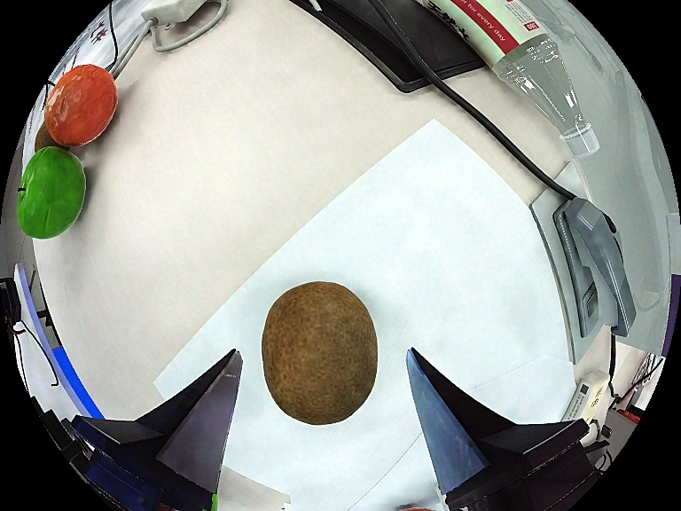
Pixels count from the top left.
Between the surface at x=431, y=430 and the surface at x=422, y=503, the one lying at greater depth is the surface at x=422, y=503.
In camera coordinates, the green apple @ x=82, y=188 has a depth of 0.110 metres.
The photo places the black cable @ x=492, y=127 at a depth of 0.121 metres.
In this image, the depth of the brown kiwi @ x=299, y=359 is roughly 0.078 metres.
